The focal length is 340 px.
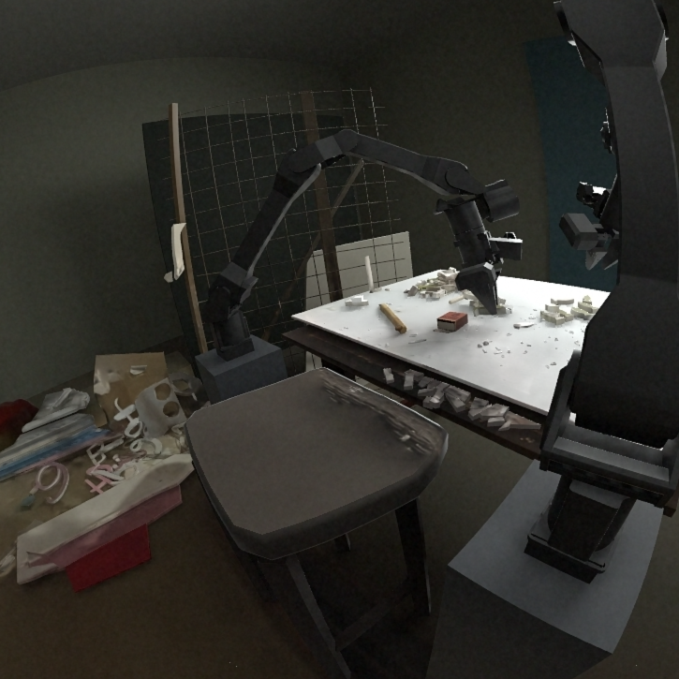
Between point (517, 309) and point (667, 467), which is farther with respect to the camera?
point (517, 309)

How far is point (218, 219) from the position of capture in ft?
5.324

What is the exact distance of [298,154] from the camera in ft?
1.560

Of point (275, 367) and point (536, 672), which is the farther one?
point (275, 367)

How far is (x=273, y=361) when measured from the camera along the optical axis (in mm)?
631

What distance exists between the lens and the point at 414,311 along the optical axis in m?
0.717

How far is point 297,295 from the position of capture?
2029 mm

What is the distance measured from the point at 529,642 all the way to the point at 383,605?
0.364 m

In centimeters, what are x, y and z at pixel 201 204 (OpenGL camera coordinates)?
(-70.6, 68.9, -154.6)

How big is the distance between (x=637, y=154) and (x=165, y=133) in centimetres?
183.8

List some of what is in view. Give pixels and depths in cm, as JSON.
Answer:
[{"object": "foam sheets", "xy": [93, 536], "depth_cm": 75.2}, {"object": "stool", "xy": [309, 492], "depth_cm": 29.7}]

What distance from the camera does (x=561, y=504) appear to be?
0.531ft

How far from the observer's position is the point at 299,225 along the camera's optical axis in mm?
1933

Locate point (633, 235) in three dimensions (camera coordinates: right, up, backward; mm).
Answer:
(157, 56, -127)

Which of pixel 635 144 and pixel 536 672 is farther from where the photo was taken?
pixel 536 672

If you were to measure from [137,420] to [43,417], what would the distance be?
558 millimetres

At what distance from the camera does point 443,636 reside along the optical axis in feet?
0.804

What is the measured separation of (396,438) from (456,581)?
0.627ft
